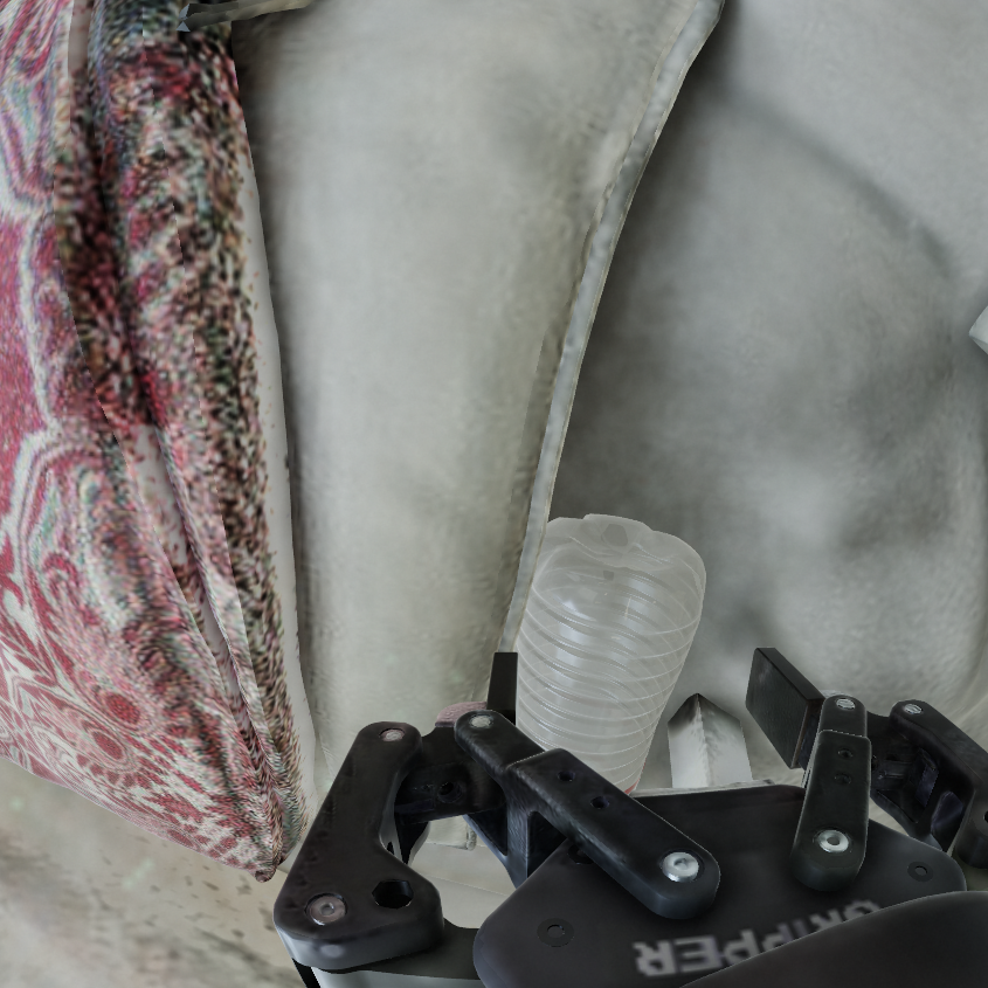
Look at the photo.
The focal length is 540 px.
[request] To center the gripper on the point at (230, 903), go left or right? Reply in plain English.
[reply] Easy: left.
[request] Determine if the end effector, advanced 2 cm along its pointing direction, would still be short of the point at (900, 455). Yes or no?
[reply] no
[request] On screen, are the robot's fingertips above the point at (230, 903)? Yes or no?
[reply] Yes.
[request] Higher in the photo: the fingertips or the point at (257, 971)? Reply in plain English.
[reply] In the photo, the fingertips appear higher than the point at (257, 971).
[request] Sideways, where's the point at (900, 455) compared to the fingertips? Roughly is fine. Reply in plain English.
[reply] It comes to 10 cm right.
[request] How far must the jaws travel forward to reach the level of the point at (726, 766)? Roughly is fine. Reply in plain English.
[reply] Roughly 3 cm ahead of the tips.
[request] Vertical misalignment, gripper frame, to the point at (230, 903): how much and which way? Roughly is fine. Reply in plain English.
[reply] That's 23 cm down, gripper frame.
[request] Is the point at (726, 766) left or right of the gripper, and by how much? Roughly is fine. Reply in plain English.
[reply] Roughly 6 cm right for the point at (726, 766).
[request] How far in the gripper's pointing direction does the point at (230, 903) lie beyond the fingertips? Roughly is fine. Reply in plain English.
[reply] About 7 cm.
